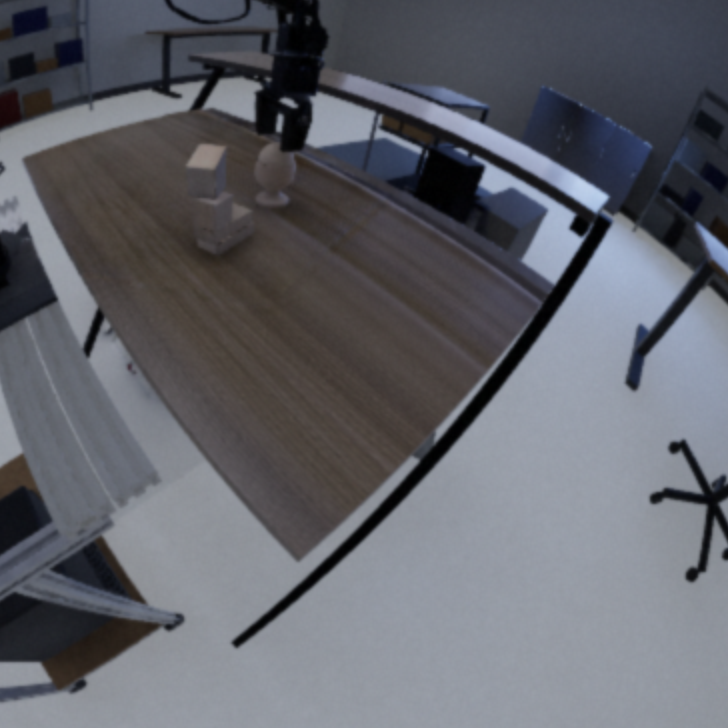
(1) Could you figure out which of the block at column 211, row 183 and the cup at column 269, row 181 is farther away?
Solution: cup
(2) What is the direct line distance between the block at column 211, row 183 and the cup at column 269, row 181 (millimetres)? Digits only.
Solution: 116
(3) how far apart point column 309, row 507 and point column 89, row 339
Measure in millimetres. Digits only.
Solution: 948
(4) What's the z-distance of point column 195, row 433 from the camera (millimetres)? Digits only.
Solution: 244
